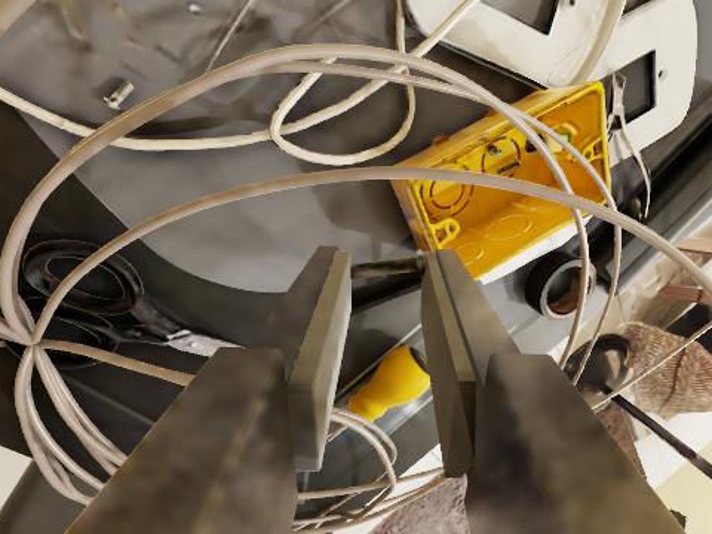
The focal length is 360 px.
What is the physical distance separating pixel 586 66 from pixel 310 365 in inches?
9.27

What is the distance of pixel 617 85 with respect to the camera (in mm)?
195

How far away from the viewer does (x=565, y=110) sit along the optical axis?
17.9cm

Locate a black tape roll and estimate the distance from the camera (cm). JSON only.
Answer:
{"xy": [556, 260], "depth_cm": 23.3}

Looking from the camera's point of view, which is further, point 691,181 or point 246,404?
point 691,181

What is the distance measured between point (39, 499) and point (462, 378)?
1.600ft

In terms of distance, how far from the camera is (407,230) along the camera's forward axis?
0.681 ft

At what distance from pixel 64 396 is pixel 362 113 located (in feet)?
0.624

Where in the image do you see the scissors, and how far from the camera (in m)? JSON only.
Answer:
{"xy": [162, 334], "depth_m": 0.189}

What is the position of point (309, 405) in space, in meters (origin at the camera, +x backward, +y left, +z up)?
(-0.041, 0.005, -0.016)

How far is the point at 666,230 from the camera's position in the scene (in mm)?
233

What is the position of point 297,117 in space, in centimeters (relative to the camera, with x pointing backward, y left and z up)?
(-17.2, 2.6, 7.0)

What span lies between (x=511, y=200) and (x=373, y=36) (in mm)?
120

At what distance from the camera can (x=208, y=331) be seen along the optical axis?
20.4 centimetres

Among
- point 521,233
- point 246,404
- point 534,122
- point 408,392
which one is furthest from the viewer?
point 408,392

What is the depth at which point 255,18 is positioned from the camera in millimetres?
154

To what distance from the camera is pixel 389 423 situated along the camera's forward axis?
267mm

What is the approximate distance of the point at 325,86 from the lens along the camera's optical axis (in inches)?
6.66

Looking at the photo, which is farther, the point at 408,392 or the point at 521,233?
the point at 408,392
